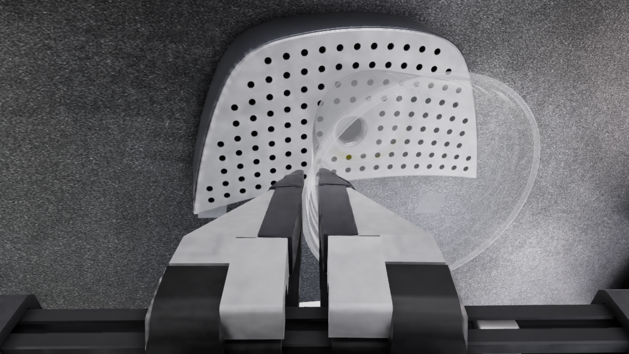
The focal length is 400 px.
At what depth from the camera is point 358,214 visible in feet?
0.35

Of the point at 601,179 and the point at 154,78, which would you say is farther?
the point at 601,179

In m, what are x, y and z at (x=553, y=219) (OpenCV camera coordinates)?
(0.223, 0.040, 0.373)

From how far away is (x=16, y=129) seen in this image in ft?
0.72

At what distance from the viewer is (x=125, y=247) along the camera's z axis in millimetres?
277

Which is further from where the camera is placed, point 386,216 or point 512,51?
point 512,51

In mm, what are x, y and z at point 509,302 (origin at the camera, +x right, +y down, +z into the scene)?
(210, 135, 432)

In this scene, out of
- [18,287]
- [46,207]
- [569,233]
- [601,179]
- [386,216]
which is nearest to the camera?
[386,216]

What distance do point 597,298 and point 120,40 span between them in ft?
0.74

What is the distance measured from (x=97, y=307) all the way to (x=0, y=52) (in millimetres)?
188

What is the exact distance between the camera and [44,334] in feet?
0.28

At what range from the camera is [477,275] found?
39.1 cm

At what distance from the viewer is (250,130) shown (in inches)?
8.45

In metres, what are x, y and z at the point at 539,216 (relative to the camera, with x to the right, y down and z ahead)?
(0.205, 0.036, 0.366)

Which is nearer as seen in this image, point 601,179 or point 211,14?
point 211,14

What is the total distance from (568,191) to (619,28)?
0.14 metres

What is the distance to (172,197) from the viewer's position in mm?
264

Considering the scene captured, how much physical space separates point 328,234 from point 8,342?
0.230 ft

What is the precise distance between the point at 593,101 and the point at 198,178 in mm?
297

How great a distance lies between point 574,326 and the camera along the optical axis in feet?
0.29

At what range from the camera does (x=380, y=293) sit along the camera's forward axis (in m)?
0.08

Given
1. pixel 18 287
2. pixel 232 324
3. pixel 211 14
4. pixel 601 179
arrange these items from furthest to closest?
pixel 601 179, pixel 18 287, pixel 211 14, pixel 232 324

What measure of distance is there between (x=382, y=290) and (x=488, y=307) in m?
0.03
